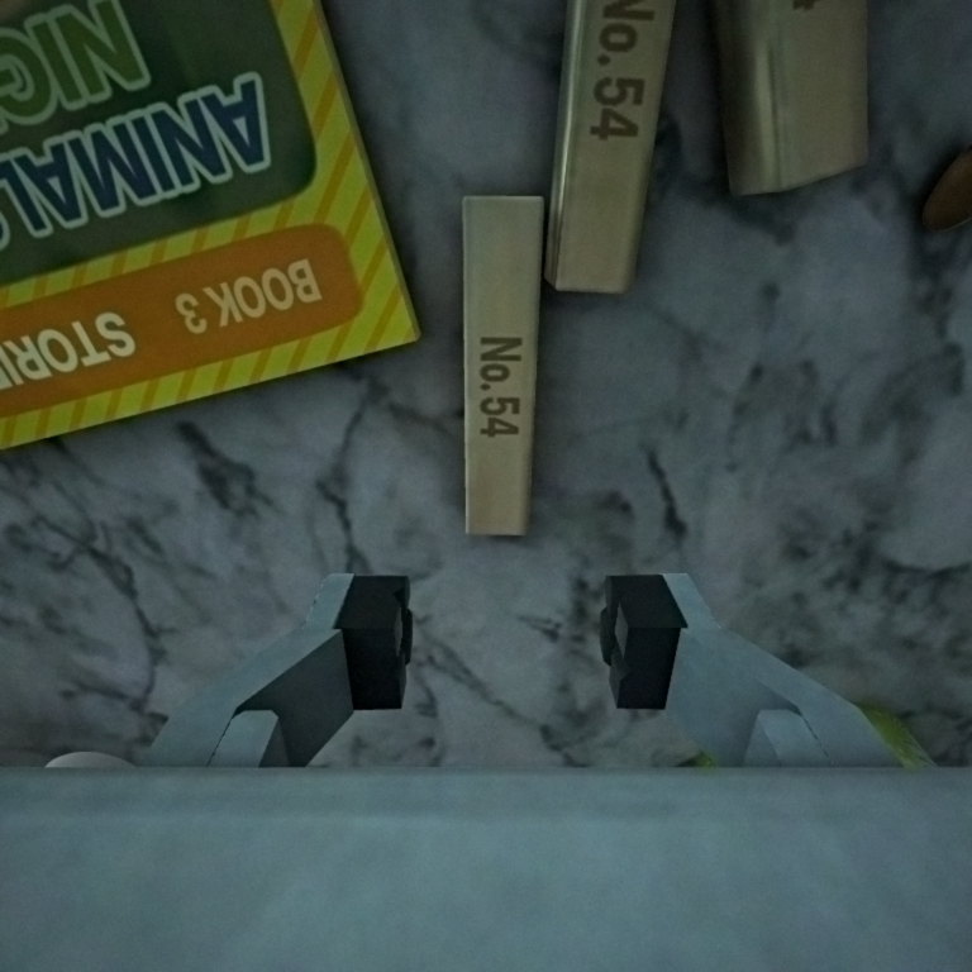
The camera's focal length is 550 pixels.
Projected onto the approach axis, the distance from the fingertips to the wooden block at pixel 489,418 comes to 0.03 m.
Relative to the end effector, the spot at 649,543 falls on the right.
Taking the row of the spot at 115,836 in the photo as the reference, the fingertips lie above it.
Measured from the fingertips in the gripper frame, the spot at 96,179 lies 0.09 m left, 0.07 m up and 0.04 m forward.
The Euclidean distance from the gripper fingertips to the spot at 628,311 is 0.08 m.
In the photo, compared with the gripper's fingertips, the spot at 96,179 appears higher.
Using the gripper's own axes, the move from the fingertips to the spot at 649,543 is 0.05 m right, 0.02 m down and 0.05 m forward.
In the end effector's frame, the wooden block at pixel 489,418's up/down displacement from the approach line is 0.03 m up.
